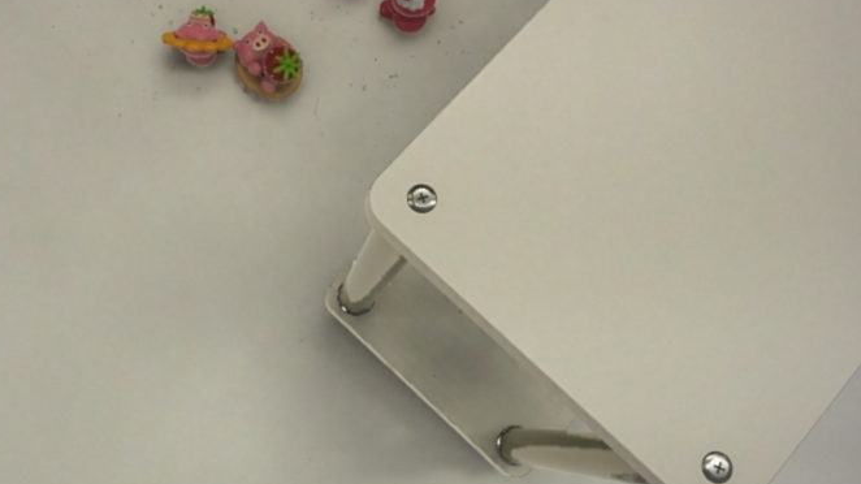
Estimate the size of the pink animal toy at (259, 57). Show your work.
Real size ~ 6.4 cm
Opposite edges: (239, 40), (296, 90)
Size in the image = sqrt((296 - 239)**2 + (90 - 40)**2) = 76 px
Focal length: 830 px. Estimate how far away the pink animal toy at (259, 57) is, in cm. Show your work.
Depth = focal length * real size / size in the image = 830 * 6.4 / 76 = 69.9 cm
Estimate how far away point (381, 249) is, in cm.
40.7
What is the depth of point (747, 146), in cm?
36.2
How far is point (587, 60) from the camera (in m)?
0.365
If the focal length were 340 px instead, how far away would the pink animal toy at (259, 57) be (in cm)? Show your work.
Depth = focal length * real size / size in the image = 340 * 6.4 / 76 = 28.6 cm
